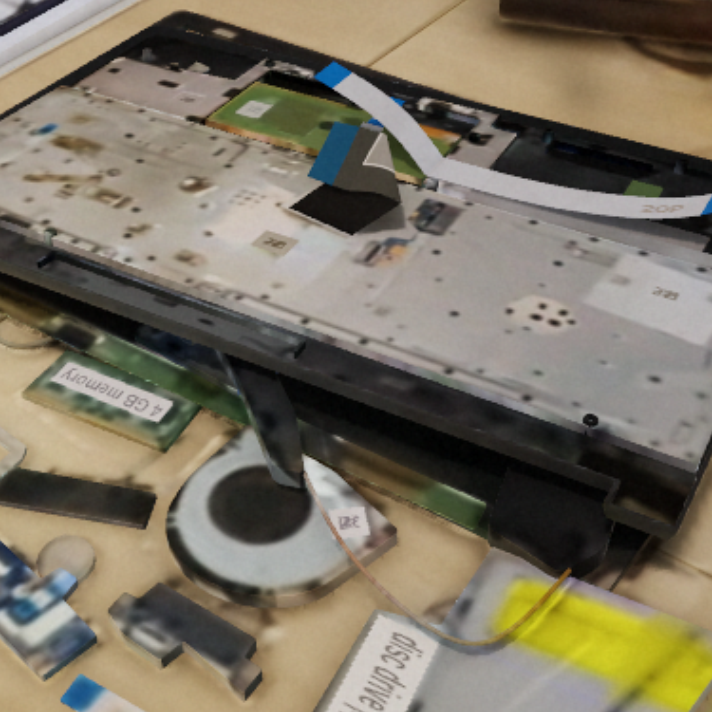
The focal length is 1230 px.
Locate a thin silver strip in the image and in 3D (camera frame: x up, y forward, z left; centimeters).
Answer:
[4, 464], at (-4.1, 45.0, 13.1)

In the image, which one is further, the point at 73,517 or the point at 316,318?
the point at 316,318

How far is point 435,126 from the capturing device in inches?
24.08

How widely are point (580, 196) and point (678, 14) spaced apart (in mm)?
188

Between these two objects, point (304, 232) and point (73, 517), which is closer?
point (73, 517)

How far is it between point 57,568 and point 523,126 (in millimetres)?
331

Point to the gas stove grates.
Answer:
(0, 31)

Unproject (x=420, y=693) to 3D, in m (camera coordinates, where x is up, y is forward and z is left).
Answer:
(-0.101, 0.370, -0.019)

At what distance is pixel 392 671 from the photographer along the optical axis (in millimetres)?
376

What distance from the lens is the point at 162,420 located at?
46.7 centimetres

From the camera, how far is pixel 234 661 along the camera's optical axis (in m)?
0.382

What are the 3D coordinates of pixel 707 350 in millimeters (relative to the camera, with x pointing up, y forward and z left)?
(2, 469, -130)

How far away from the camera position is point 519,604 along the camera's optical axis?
395 millimetres

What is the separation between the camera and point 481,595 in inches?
15.65

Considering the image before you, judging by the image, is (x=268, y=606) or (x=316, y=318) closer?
(x=268, y=606)

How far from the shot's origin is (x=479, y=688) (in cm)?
37.2

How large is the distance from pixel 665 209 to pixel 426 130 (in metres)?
0.129

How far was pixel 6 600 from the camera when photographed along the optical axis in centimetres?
40.1

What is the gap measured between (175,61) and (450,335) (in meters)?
0.276
